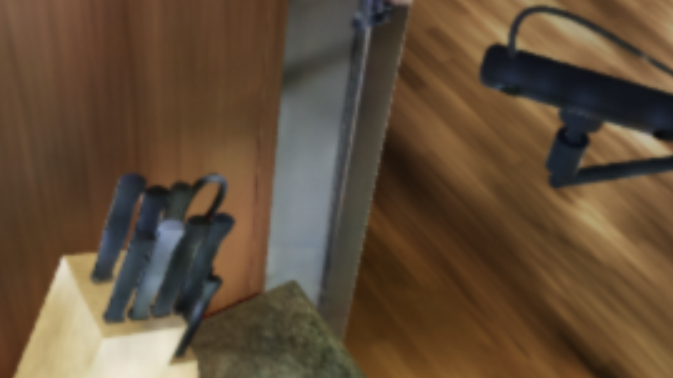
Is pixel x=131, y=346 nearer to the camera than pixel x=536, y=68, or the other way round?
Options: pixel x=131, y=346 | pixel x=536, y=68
pixel x=536, y=68
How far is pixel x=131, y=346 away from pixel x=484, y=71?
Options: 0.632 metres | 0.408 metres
0.408 metres
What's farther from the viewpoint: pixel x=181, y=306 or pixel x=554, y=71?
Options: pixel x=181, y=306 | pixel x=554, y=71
pixel x=181, y=306
